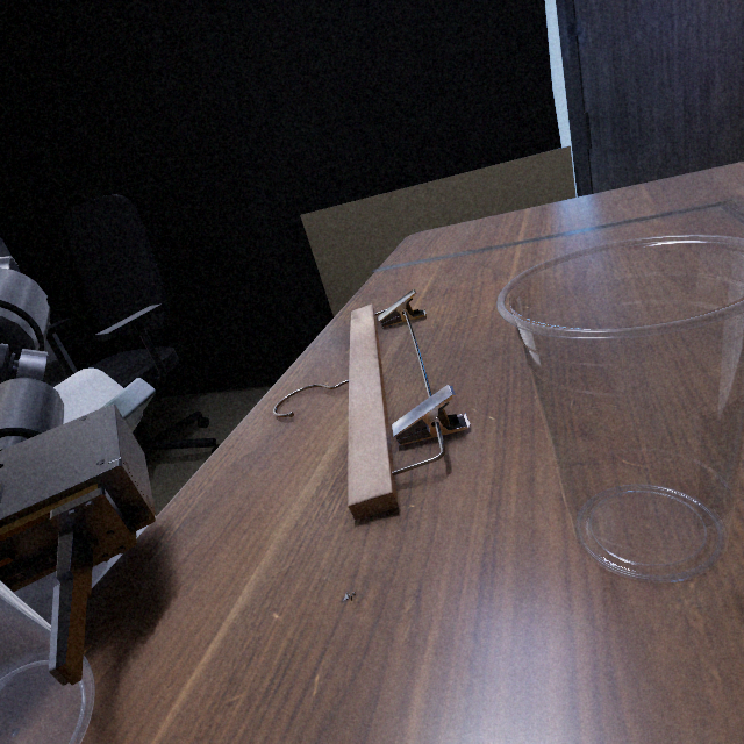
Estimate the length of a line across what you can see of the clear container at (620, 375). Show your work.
Actual span ≈ 14.2 cm
Endpoints: (620, 240), (620, 575)
Apparent span = 575 − 240 = 335 px
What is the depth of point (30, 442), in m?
0.31
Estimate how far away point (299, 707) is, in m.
0.21
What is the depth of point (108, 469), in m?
0.27
